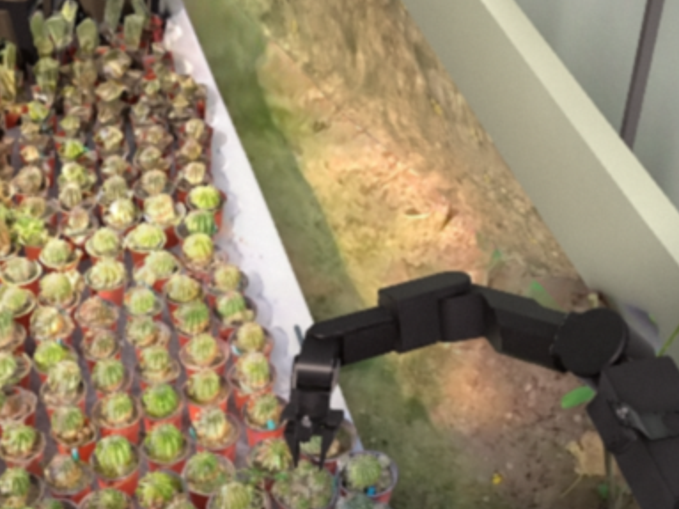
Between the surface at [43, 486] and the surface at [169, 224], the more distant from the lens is the surface at [169, 224].
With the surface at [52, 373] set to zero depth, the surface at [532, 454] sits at 0.64 m.
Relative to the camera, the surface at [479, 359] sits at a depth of 3.35 m.
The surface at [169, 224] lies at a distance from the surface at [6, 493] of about 0.81 m.
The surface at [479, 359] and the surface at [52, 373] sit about 1.27 m from each other.
